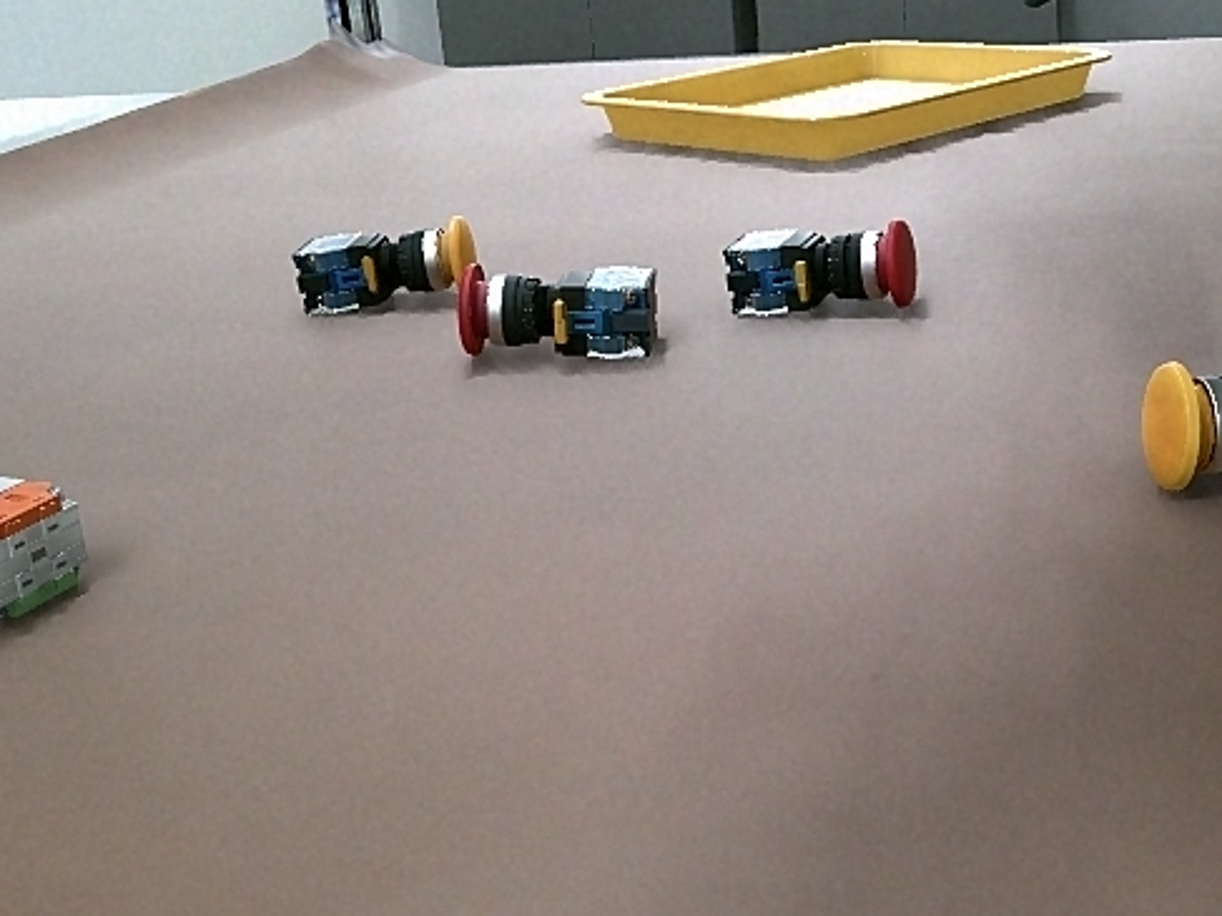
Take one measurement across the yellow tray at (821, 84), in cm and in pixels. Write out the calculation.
Actual size ≈ 36.1 cm
Edge pixels: (635, 140), (1108, 51)
Size in pixels = sqrt((1108 - 635)^2 + (140 - 51)^2) = 481 px
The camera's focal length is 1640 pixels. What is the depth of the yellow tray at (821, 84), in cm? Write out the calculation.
Depth = focal length * actual size / size in pixels = 1640 * 36.1 / 481 = 123.1 cm
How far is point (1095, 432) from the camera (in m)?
0.550
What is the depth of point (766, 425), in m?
0.580
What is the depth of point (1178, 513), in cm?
48.2
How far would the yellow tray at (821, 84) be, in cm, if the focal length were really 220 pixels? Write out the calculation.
Depth = focal length * actual size / size in pixels = 220 * 36.1 / 481 = 16.5 cm
